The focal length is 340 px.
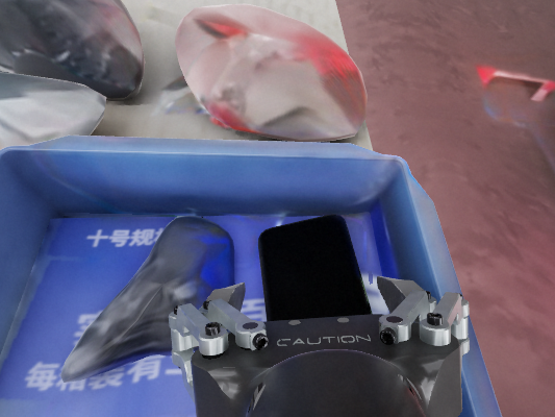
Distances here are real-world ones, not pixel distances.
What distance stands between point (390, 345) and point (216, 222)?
7.83 inches

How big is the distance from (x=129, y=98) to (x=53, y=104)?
8.9 centimetres

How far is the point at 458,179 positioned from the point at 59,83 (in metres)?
1.217

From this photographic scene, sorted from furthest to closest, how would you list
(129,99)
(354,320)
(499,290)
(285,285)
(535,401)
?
1. (499,290)
2. (535,401)
3. (129,99)
4. (285,285)
5. (354,320)

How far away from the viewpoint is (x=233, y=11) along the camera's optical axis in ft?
1.220

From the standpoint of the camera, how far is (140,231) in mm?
272

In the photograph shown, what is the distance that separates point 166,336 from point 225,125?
0.699 feet

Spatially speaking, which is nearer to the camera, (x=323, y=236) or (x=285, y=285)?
(x=285, y=285)

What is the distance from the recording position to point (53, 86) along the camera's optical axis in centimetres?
28.1

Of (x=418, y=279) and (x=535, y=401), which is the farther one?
(x=535, y=401)

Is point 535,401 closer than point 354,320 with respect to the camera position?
No

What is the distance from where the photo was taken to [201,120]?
352 mm

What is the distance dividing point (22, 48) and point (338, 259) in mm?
354

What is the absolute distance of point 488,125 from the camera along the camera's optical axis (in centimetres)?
134.4

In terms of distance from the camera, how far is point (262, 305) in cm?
25.3

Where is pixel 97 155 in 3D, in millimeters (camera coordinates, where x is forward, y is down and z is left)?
(227, -35, 119)

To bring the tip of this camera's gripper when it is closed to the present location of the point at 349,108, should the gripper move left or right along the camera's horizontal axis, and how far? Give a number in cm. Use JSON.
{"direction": "right", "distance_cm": 5.1}

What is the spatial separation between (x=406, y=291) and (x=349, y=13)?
188.0 centimetres

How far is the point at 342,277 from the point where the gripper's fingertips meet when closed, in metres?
0.037

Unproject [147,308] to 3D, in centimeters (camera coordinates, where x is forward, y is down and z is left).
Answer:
(21.5, 6.3, 8.2)

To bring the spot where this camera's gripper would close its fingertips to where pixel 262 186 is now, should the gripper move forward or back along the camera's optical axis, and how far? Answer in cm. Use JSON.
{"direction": "forward", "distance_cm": 2.5}

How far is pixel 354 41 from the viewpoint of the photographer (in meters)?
1.577

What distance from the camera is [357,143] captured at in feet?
1.163

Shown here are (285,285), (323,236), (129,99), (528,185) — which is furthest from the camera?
(528,185)

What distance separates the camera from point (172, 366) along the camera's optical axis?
227mm

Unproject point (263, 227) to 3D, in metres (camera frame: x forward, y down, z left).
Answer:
(0.288, 0.017, 0.011)

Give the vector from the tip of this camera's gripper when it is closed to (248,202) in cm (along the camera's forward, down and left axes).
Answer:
(4.3, -5.5, 4.7)
